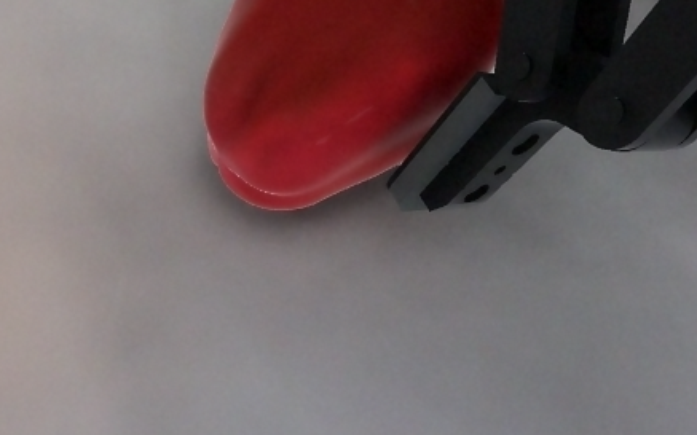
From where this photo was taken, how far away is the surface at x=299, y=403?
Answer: Roughly 0.135 m from the viewpoint.
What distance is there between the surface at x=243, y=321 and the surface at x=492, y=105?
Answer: approx 0.078 m
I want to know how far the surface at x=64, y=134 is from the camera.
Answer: It's about 0.162 m away.
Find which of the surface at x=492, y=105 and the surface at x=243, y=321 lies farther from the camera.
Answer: The surface at x=243, y=321 sits farther back.
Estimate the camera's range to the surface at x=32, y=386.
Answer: I'd say 0.124 m.
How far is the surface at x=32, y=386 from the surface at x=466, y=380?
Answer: The distance is about 0.102 m.
